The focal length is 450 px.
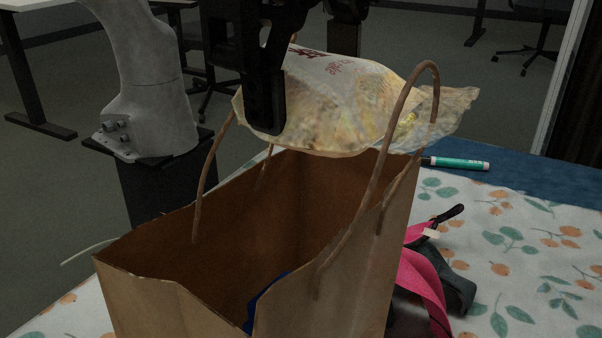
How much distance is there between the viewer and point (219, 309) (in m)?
0.391

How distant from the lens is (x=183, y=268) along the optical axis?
1.112 ft

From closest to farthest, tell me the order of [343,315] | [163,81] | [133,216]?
[343,315], [163,81], [133,216]

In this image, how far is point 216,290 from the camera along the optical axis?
0.382 meters

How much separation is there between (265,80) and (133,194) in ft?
2.539

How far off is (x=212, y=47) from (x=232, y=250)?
218 millimetres

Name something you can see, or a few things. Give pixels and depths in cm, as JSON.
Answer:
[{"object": "pink cloth pouch", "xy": [416, 271], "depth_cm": 44.3}]

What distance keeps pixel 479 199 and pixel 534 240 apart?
0.105 metres

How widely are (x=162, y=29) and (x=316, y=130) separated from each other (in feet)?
2.026

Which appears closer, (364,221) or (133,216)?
(364,221)

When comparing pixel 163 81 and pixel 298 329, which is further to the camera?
pixel 163 81

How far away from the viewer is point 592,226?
2.202ft

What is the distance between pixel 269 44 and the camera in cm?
21.7

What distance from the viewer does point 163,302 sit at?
0.800 feet

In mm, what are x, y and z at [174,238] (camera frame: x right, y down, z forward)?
(-85, 47, 304)

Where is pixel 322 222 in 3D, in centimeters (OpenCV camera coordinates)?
(2.1, 5.0, 42.6)

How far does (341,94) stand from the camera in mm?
240

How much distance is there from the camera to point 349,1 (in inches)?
10.73
